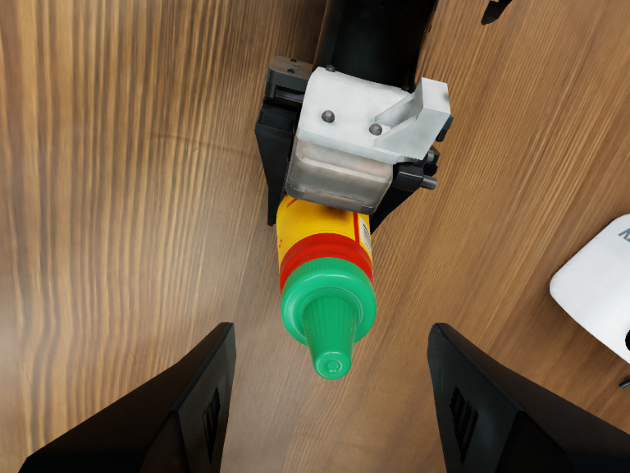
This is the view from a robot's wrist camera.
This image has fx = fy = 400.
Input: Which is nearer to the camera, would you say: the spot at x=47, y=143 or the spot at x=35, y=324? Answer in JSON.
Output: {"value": "spot at x=47, y=143"}
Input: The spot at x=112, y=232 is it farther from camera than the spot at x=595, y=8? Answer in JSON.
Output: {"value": true}
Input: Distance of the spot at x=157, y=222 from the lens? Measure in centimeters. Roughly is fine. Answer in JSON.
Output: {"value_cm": 31}
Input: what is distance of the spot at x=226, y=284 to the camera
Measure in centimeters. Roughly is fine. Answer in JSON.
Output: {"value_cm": 34}
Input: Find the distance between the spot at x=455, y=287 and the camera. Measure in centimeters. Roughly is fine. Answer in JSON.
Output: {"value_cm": 34}
